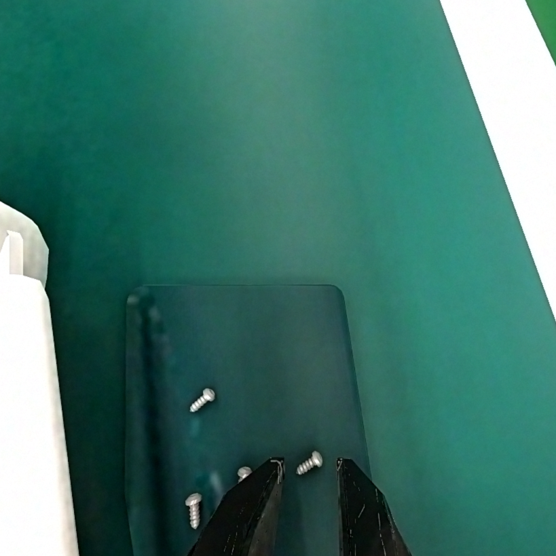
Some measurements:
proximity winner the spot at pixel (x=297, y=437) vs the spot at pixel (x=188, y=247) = The spot at pixel (x=297, y=437).
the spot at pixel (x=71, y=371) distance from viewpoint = 11.7 centimeters.
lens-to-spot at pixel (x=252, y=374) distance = 10.2 centimeters.
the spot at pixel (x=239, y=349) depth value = 10.5 centimeters.
